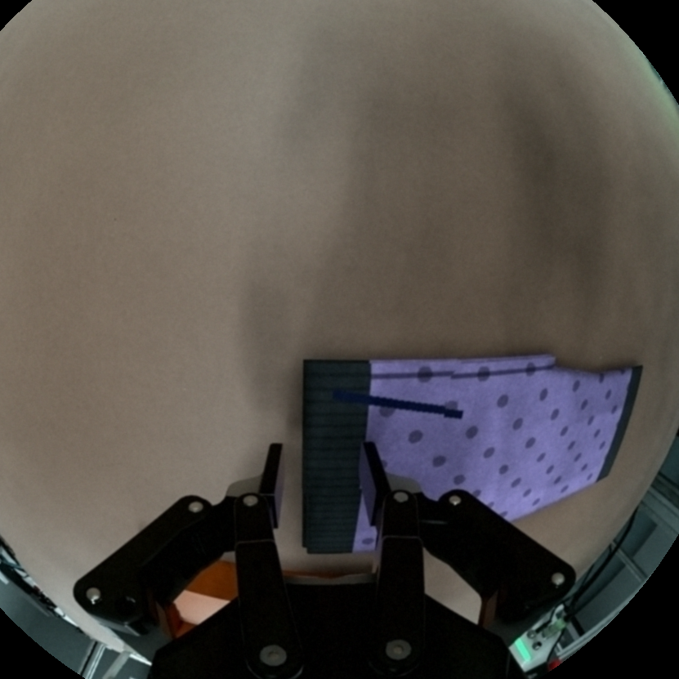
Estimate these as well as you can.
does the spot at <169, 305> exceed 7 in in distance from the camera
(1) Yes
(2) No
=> (2) No
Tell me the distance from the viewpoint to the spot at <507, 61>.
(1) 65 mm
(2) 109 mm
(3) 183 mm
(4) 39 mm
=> (2) 109 mm
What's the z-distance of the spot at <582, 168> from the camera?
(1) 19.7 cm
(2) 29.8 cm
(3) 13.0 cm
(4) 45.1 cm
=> (3) 13.0 cm
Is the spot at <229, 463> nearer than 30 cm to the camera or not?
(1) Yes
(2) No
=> (1) Yes
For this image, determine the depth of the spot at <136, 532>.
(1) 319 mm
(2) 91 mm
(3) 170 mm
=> (3) 170 mm
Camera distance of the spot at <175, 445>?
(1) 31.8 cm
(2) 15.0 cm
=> (2) 15.0 cm
